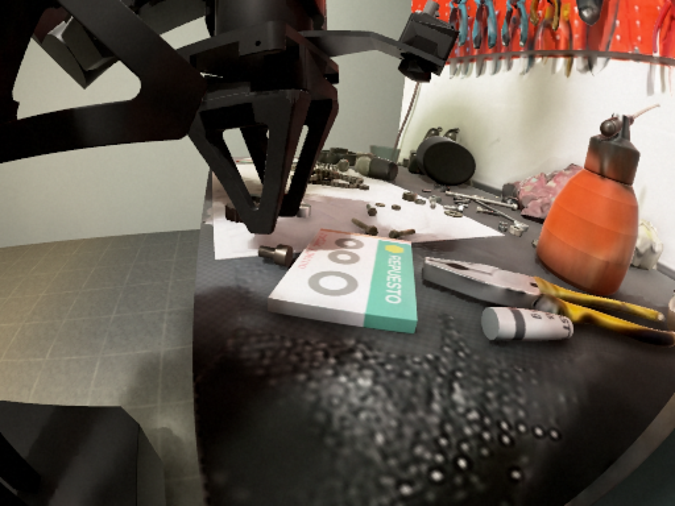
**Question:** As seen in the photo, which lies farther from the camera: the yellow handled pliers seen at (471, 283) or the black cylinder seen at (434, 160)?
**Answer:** the black cylinder

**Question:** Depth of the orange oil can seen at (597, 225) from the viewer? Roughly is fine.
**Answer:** about 7 inches

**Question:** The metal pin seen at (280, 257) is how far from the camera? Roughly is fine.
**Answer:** about 7 inches

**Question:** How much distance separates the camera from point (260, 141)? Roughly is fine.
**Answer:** about 7 inches

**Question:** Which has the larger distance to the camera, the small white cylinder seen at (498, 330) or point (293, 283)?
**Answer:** point (293, 283)

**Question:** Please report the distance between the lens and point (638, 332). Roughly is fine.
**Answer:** about 5 inches

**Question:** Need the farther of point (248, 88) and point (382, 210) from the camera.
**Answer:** point (382, 210)

